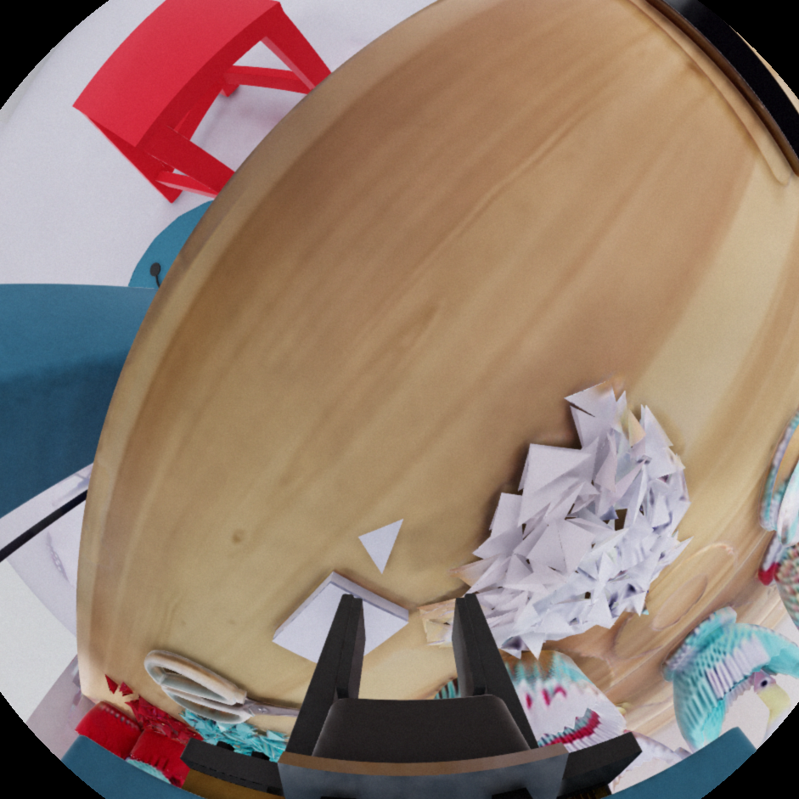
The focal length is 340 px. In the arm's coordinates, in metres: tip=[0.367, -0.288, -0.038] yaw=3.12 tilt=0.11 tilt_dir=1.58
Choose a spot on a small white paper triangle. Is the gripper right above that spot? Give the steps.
Small white paper triangle: pixel (379, 554)
Going straight down, the gripper lands at: (407, 568)
Offset right in the image ≈ -0.011 m
Offset up in the image ≈ 0.010 m
Image right, in the arm's axes = (cos(yaw), sin(yaw)) = (cos(3.12), sin(3.12)) = (-1.000, 0.022)
Image up, in the arm's axes = (-sin(yaw), cos(yaw)) = (-0.022, -1.000)
Move = offset right × image right + offset up × image up = -0.011 × (-1.000, 0.022) + 0.010 × (-0.022, -1.000) = (0.011, -0.010) m
Target = tip + move = (0.367, -0.288) + (0.011, -0.010) = (0.378, -0.298) m
Length of the move = √(0.011² + (-0.010)²) = 0.015 m
Lined up (within 0.02 m)? 0.015 < 0.02, so yes
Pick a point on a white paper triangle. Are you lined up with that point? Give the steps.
White paper triangle: pixel (603, 403)
Going straight down, the gripper lands at: (407, 568)
Offset right in the image ≈ 0.074 m
Offset up in the image ≈ 0.074 m
Image right, in the arm's axes = (cos(yaw), sin(yaw)) = (cos(3.12), sin(3.12)) = (-1.000, 0.022)
Image up, in the arm's axes = (-sin(yaw), cos(yaw)) = (-0.022, -1.000)
Move = offset right × image right + offset up × image up = 0.074 × (-1.000, 0.022) + 0.074 × (-0.022, -1.000) = (-0.076, -0.072) m
Target = tip + move = (0.367, -0.288) + (-0.076, -0.072) = (0.291, -0.360) m
Length of the move = √((-0.076)² + (-0.072)²) = 0.105 m
Lined up (within 0.02 m)? 0.105 ≥ 0.02, so no
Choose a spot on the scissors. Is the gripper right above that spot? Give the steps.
Scissors: pixel (232, 709)
Going straight down, the gripper lands at: (407, 568)
Offset right in the image ≈ -0.130 m
Offset up in the image ≈ -0.160 m
Image right, in the arm's axes = (cos(yaw), sin(yaw)) = (cos(3.12), sin(3.12)) = (-1.000, 0.022)
Image up, in the arm's axes = (-sin(yaw), cos(yaw)) = (-0.022, -1.000)
Move = offset right × image right + offset up × image up = -0.130 × (-1.000, 0.022) + (-0.160) × (-0.022, -1.000) = (0.134, 0.157) m
Target = tip + move = (0.367, -0.288) + (0.134, 0.157) = (0.501, -0.131) m
Length of the move = √(0.134² + 0.157²) = 0.206 m
Lined up (within 0.02 m)? 0.206 ≥ 0.02, so no
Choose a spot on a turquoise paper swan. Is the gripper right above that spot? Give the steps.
Turquoise paper swan: pixel (689, 657)
Going straight down, the gripper lands at: (407, 568)
Offset right in the image ≈ 0.232 m
Offset up in the image ≈ -0.136 m
Image right, in the arm's axes = (cos(yaw), sin(yaw)) = (cos(3.12), sin(3.12)) = (-1.000, 0.022)
Image up, in the arm's axes = (-sin(yaw), cos(yaw)) = (-0.022, -1.000)
Move = offset right × image right + offset up × image up = 0.232 × (-1.000, 0.022) + (-0.136) × (-0.022, -1.000) = (-0.229, 0.141) m
Target = tip + move = (0.367, -0.288) + (-0.229, 0.141) = (0.138, -0.147) m
Length of the move = √((-0.229)² + 0.141²) = 0.269 m
Lined up (within 0.02 m)? 0.269 ≥ 0.02, so no
